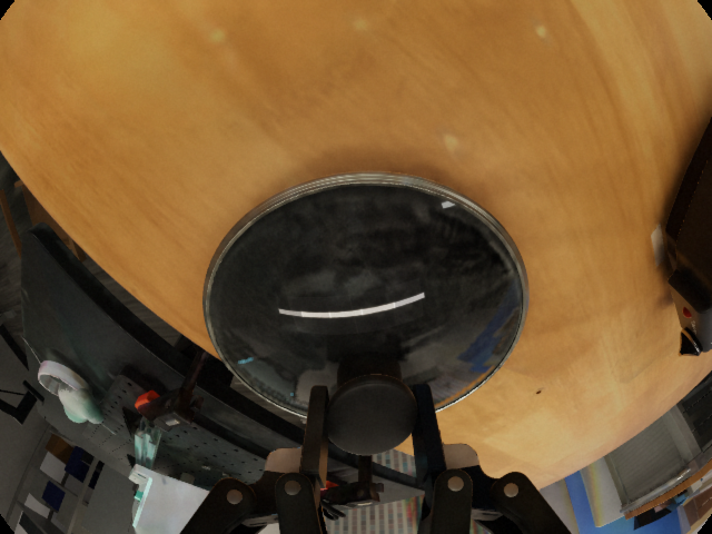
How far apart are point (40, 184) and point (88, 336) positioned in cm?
14.8

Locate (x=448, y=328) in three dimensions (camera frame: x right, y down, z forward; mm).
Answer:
(39, 26, 120)

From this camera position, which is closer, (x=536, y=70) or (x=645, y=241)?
(x=536, y=70)

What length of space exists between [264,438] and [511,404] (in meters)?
0.240

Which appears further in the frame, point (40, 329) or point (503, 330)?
point (40, 329)

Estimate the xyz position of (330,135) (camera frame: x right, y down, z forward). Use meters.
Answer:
(-0.010, -0.054, 0.114)

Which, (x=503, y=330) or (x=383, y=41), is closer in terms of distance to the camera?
(x=383, y=41)

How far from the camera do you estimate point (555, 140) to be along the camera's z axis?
0.359 feet

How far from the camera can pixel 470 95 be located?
0.103m

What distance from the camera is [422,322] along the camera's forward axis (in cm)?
11.6

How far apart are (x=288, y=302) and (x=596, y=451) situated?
64.1 centimetres

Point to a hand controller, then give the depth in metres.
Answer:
[76,388], 0.217 metres

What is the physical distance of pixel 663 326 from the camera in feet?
0.591

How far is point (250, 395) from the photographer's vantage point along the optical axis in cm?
145.8

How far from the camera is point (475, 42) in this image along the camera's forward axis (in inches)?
3.56

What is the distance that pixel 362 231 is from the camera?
105 mm

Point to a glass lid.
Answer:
(323,299)

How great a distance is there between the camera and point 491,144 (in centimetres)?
11.4

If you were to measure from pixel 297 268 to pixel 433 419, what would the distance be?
7.5 centimetres
